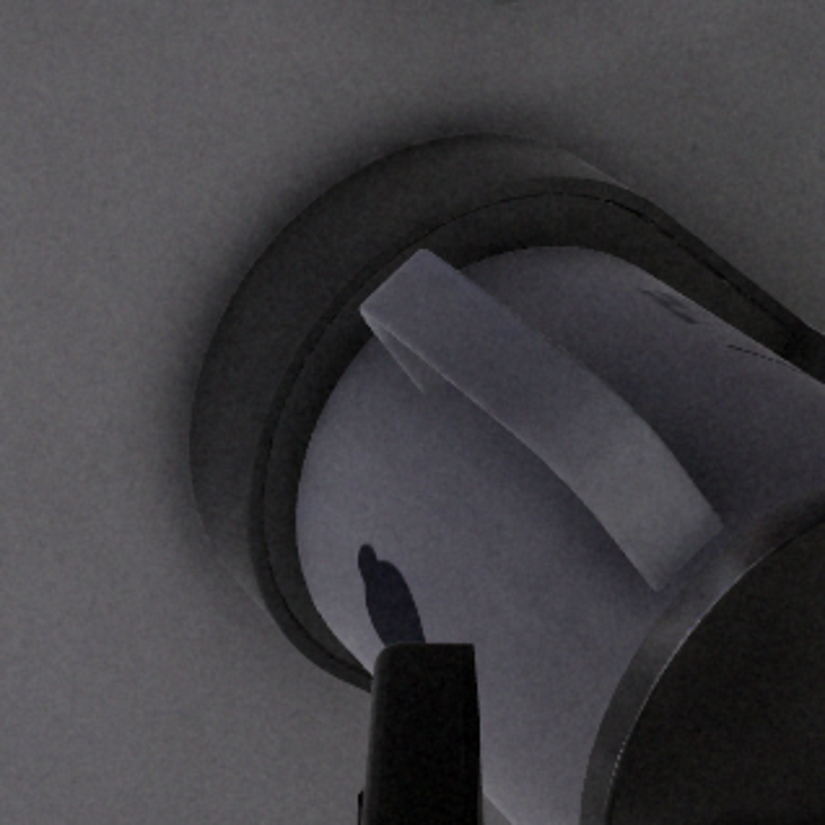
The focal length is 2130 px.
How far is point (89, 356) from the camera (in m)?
0.38
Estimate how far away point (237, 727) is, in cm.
43.2
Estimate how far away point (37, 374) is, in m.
0.38
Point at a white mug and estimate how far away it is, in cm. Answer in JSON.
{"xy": [771, 631], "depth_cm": 38.8}
